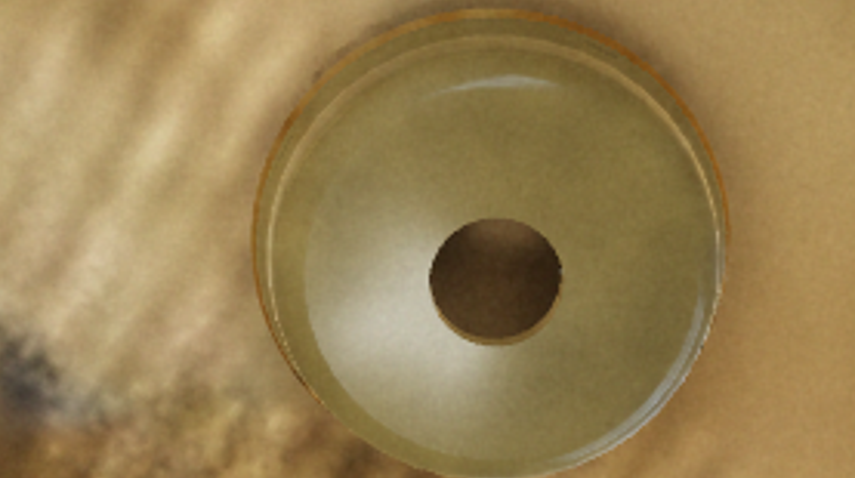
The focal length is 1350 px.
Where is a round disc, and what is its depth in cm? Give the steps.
Pixel: (535, 127)
Edges: (324, 74), (660, 409)
Apparent span = sqrt((660 - 324)**2 + (409 - 74)**2) = 474 px
True span ~ 4.1 cm
Depth = focal length * true span / apparent span = 1350 * 4.1 / 474 = 11.7 cm
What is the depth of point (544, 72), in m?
0.11
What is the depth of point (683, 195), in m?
0.11
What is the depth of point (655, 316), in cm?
11.4
